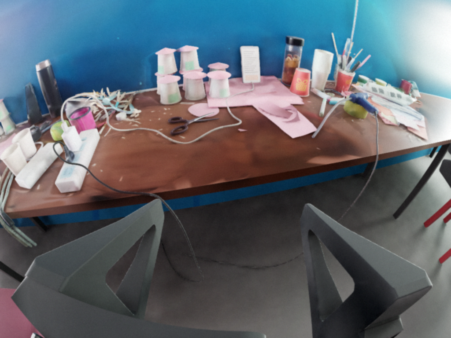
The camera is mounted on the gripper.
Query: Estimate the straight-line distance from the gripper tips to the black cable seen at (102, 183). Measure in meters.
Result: 0.330 meters
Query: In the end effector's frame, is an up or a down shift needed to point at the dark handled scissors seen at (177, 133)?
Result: down
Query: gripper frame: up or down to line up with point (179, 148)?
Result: down
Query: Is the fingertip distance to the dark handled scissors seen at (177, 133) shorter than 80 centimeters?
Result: yep
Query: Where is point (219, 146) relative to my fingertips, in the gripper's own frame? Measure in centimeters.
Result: left by 3.3 centimeters; down by 11.8 centimeters; forward by 33.2 centimeters
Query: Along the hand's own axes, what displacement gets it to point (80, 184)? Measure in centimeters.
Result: left by 30.8 centimeters; down by 13.5 centimeters; forward by 19.4 centimeters
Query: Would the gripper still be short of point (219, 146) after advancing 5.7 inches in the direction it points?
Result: yep
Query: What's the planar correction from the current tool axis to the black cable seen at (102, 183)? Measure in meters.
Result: left by 0.241 meters; down by 0.125 meters
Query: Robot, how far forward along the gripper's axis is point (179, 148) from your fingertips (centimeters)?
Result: 32.3 centimeters
